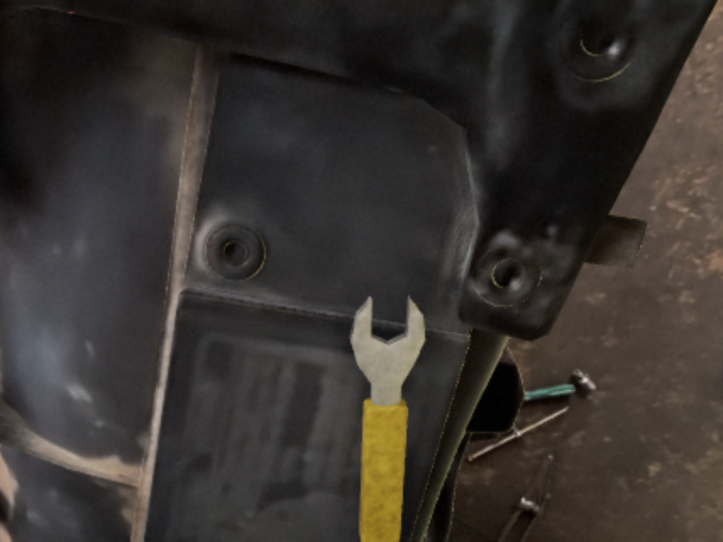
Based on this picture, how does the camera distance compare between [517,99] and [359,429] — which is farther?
[359,429]

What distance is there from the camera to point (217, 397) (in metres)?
0.17

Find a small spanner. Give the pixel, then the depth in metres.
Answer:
(386, 451), 0.177 metres

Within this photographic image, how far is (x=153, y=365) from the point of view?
18.3 cm

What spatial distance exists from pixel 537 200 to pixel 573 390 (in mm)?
976

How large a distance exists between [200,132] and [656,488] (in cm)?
118.8

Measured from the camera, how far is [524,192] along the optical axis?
14.3 centimetres

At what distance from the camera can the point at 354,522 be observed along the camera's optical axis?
192mm

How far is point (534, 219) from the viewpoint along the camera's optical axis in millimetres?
147

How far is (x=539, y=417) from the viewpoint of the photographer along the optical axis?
42.31 inches

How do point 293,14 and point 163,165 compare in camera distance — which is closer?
point 293,14

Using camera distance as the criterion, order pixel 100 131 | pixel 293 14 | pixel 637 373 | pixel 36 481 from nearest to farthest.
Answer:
pixel 293 14, pixel 100 131, pixel 36 481, pixel 637 373

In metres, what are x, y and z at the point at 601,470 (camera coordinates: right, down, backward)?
(0.424, 0.351, -1.106)

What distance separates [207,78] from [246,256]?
0.154 feet

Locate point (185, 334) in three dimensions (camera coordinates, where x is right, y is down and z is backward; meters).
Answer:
(-0.047, 0.017, -0.164)

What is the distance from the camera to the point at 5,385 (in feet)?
0.67

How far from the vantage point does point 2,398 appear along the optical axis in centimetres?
20.9

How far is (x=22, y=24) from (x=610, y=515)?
48.03 inches
